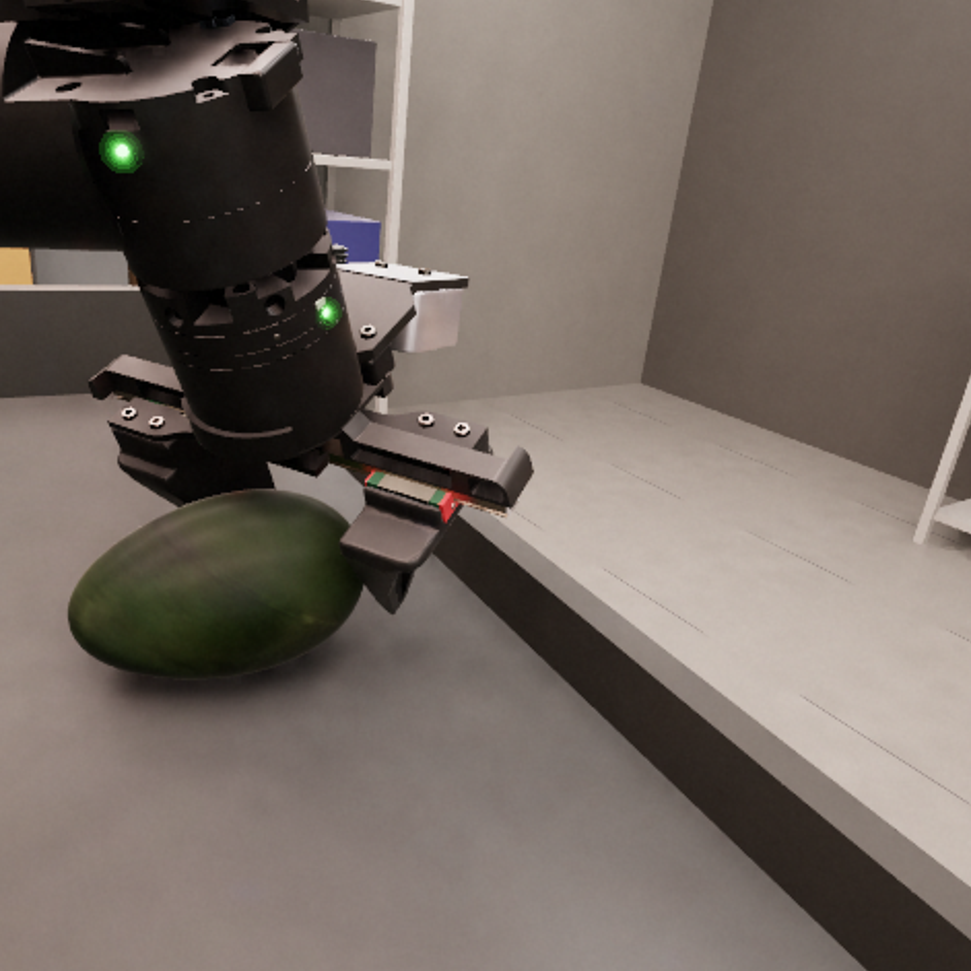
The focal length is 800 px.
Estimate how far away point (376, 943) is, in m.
0.198
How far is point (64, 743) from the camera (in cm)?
25.3
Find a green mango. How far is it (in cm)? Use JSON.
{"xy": [238, 594], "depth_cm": 25.7}
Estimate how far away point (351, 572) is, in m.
0.282
